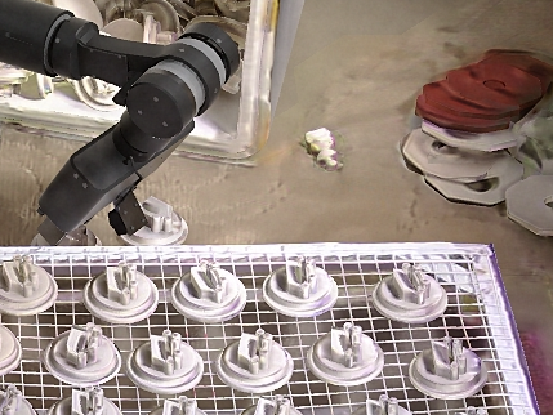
> From the camera, how far is the white wire tray @ (x=465, y=275) in m? A rough figure will do.
2.5 metres
> 2 metres — is pixel (x=186, y=353) closer than that to the camera?
no
> How far is pixel (x=186, y=353) located from pixel (x=521, y=233) in m? A rough figure will do.
0.4 metres
> How far does pixel (x=290, y=300) lie from the point of view of this shot in m? A rough figure will do.
2.4 metres
> How far does the camera sit from pixel (x=219, y=357) in m? A rough figure will do.
2.4 metres
